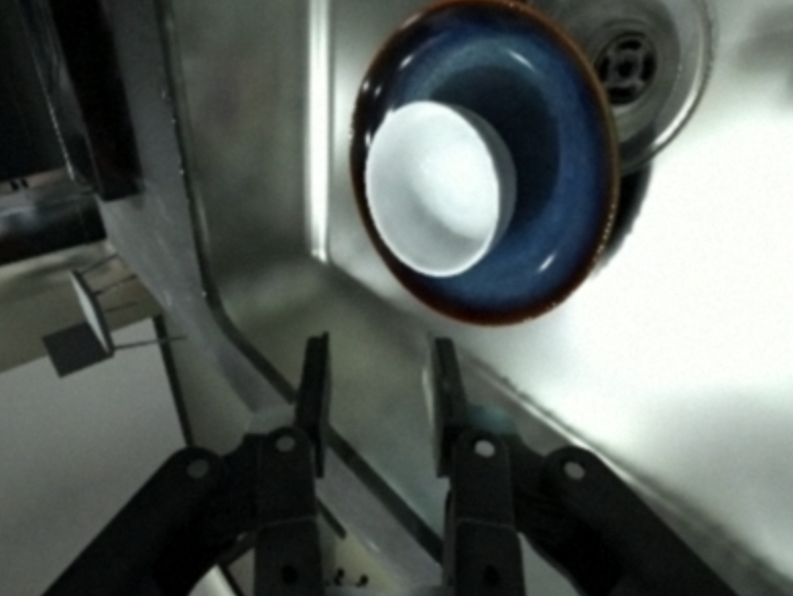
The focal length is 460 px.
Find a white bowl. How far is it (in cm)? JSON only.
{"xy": [458, 218], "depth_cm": 35.5}
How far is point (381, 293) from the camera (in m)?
0.483
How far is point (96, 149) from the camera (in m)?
0.439
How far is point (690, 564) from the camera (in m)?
0.083
